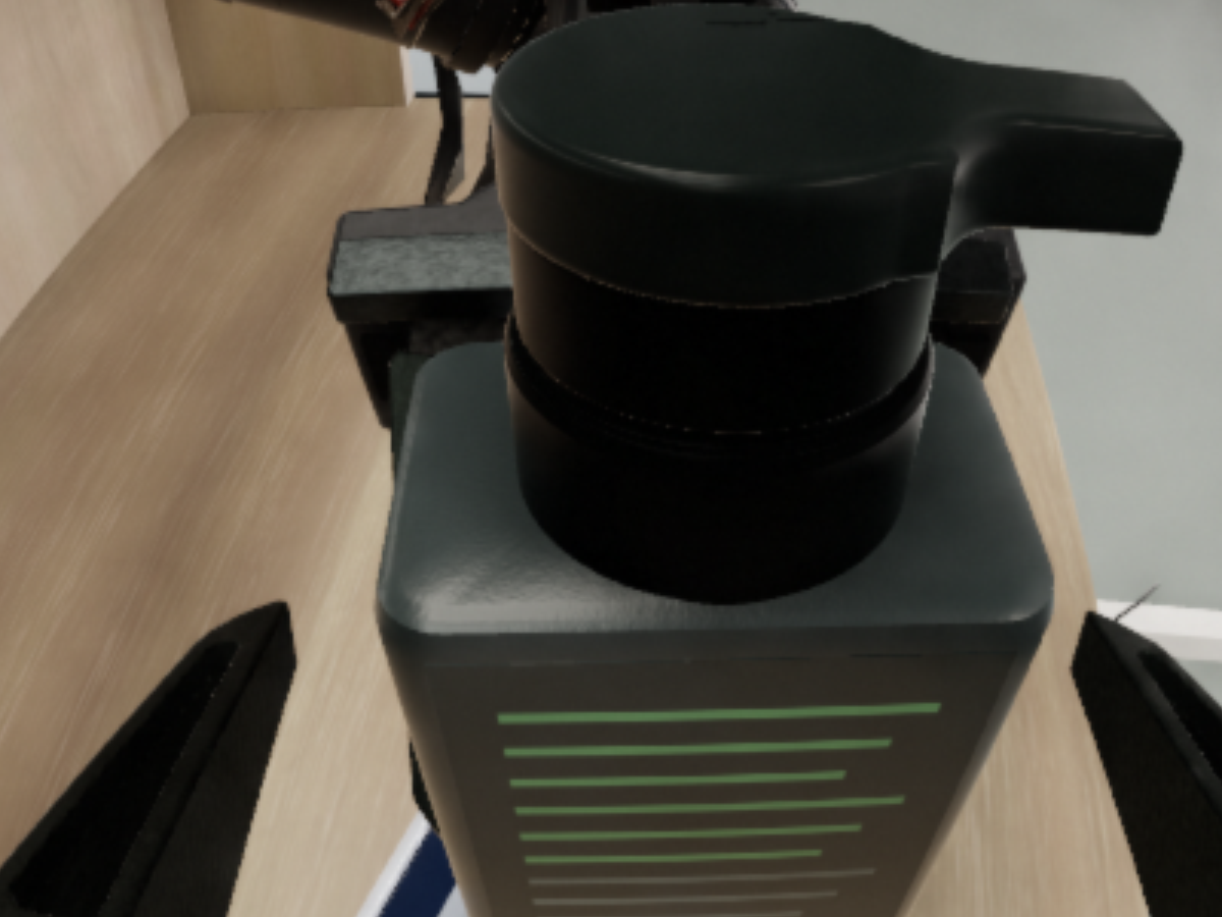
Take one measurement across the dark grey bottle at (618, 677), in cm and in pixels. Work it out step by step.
Physical size ≈ 5.5 cm
Edge pixels: (391, 677), (1025, 677)
Size in pixels = 1025 - 391 = 634 px
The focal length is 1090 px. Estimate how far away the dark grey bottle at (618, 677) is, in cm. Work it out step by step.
Depth = focal length × physical size / size in pixels = 1090 × 5.5 / 634 = 9.5 cm
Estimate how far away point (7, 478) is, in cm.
40.6
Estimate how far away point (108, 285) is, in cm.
49.6
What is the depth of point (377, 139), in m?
0.585
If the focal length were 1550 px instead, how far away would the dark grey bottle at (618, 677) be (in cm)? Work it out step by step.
Depth = focal length × physical size / size in pixels = 1550 × 5.5 / 634 = 13.4 cm
